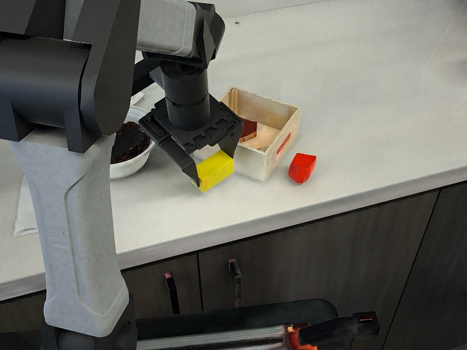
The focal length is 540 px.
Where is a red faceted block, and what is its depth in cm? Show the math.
Location: (300, 172)
Edges: (294, 181), (308, 154)
Apparent size = √((308 − 294)² + (181 − 154)²) = 30 px
Real size ≈ 4.6 cm
Depth = focal length × real size ÷ apparent size = 540 × 4.6 ÷ 30 = 82.8 cm
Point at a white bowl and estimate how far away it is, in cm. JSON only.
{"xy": [130, 168], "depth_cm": 84.5}
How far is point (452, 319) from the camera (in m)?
1.34
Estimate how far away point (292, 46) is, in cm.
115.1
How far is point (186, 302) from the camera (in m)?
0.92
